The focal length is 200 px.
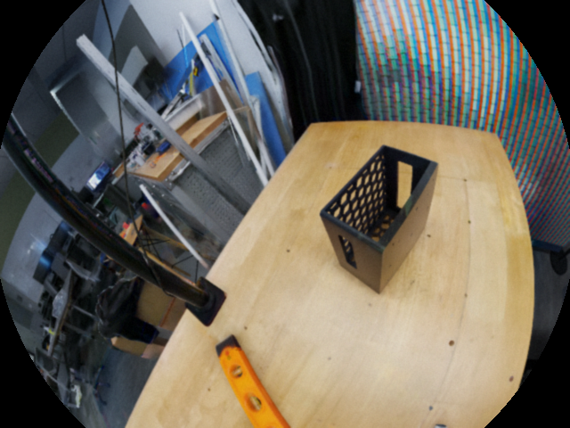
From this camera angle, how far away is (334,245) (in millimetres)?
244

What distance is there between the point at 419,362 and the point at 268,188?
461mm

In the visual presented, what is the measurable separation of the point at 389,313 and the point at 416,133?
43.4 cm

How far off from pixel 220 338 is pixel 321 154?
467 mm

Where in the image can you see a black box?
[385,255]

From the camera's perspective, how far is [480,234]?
0.215 metres

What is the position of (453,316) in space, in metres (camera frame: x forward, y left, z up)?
(0.175, -0.224, -0.136)

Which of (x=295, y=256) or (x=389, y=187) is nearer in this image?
(x=389, y=187)

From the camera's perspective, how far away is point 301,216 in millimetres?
394

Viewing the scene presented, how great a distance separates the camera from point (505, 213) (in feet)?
0.662

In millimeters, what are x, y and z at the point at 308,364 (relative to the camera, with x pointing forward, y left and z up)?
(220, -32, -205)

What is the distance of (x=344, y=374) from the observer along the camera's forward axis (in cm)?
19.4

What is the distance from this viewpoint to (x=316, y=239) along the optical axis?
0.347 meters

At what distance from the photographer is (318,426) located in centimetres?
15.3

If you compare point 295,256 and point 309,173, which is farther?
point 309,173

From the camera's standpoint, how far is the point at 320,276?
0.985ft

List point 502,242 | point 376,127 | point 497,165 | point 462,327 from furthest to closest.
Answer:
1. point 376,127
2. point 497,165
3. point 502,242
4. point 462,327

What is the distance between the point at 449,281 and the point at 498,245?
117 millimetres
